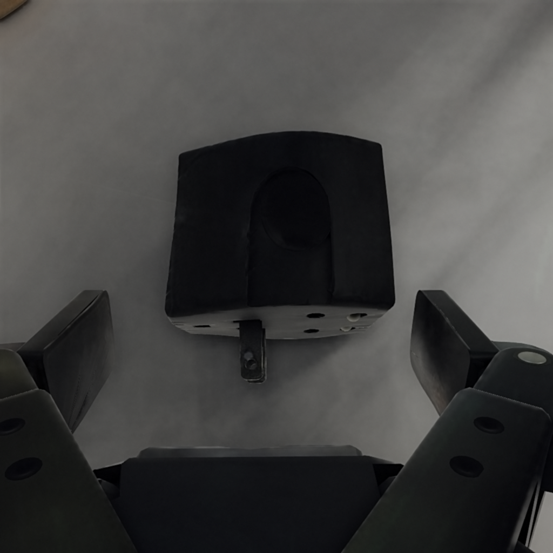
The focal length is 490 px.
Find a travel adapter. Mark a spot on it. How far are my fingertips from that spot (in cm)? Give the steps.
Where the fingertips would meet: pixel (266, 312), depth ≈ 13.9 cm
Travel adapter: pixel (320, 205), depth ≈ 12.9 cm
Ahead = object depth - fingertip depth = 12.9 - 13.9 = -1.0 cm
Right of the fingertips ≈ 1.4 cm
Down from the fingertips ≈ -2.9 cm
Straight-line distance = √(ahead² + right² + down²) = √((-1.0)² + 1.4² + (-2.9)²) = 3.4 cm
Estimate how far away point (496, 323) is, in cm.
17.5
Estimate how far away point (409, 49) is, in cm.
20.9
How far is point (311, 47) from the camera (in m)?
0.207
